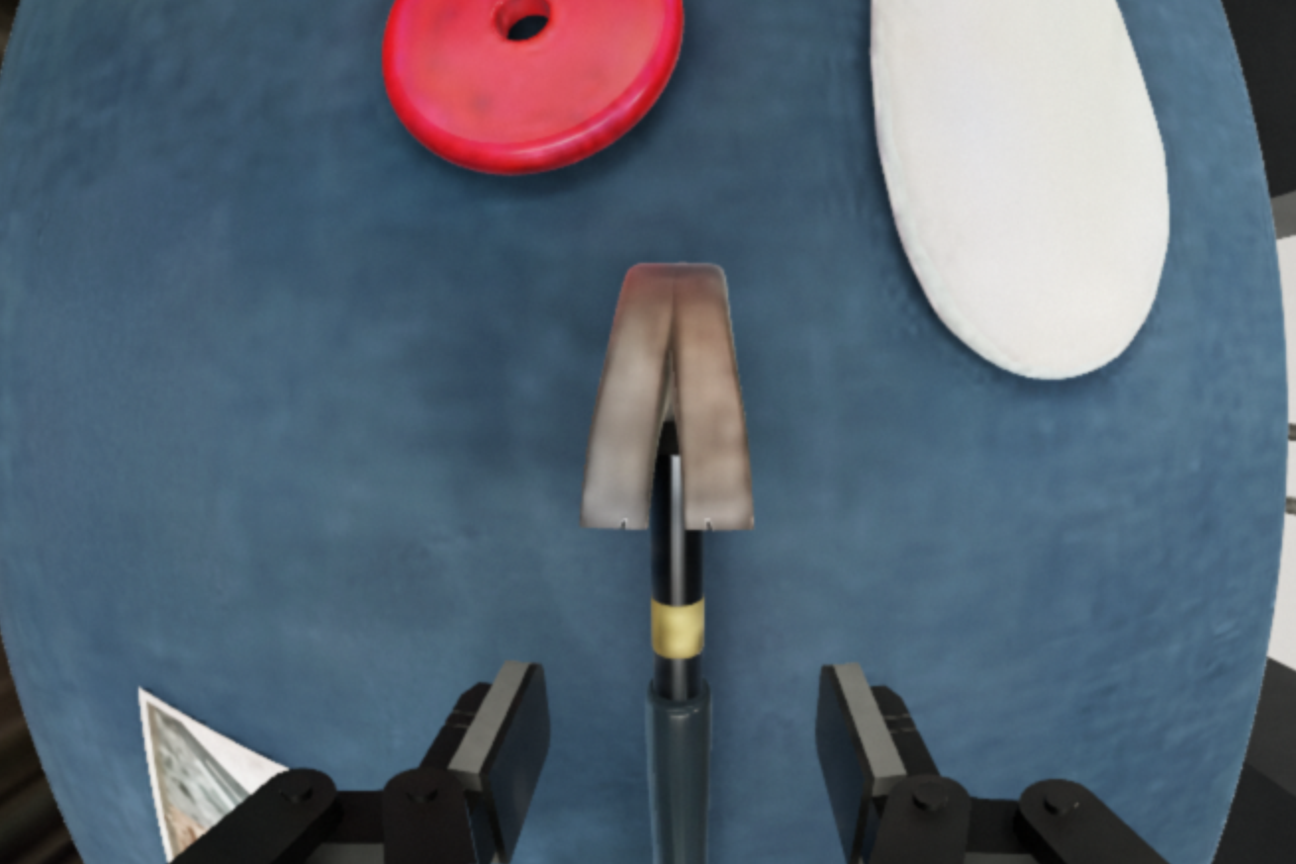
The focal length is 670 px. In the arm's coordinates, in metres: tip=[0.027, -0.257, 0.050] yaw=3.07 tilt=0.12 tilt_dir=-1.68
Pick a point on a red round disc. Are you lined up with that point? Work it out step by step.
Red round disc: pixel (533, 103)
Going straight down, the gripper lands at: (684, 652)
Offset right in the image ≈ -0.043 m
Offset up in the image ≈ 0.142 m
Image right, in the arm's axes = (cos(yaw), sin(yaw)) = (cos(3.07), sin(3.07)) = (-0.997, 0.072)
Image up, in the arm's axes = (-sin(yaw), cos(yaw)) = (-0.072, -0.997)
Move = offset right × image right + offset up × image up = -0.043 × (-0.997, 0.072) + 0.142 × (-0.072, -0.997) = (0.033, -0.145) m
Target = tip + move = (0.027, -0.257) + (0.033, -0.145) = (0.060, -0.402) m
Distance to move = √(0.033² + (-0.145)²) = 0.149 m
Lined up (within 0.02 m)? 0.149 ≥ 0.02, so no
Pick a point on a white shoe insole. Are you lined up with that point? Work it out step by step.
White shoe insole: pixel (988, 159)
Going straight down, the gripper lands at: (684, 652)
Offset right in the image ≈ 0.089 m
Offset up in the image ≈ 0.129 m
Image right, in the arm's axes = (cos(yaw), sin(yaw)) = (cos(3.07), sin(3.07)) = (-0.997, 0.072)
Image up, in the arm's axes = (-sin(yaw), cos(yaw)) = (-0.072, -0.997)
Move = offset right × image right + offset up × image up = 0.089 × (-0.997, 0.072) + 0.129 × (-0.072, -0.997) = (-0.098, -0.122) m
Target = tip + move = (0.027, -0.257) + (-0.098, -0.122) = (-0.071, -0.379) m
Distance to move = √((-0.098)² + (-0.122)²) = 0.156 m
Lined up (within 0.02 m)? 0.156 ≥ 0.02, so no
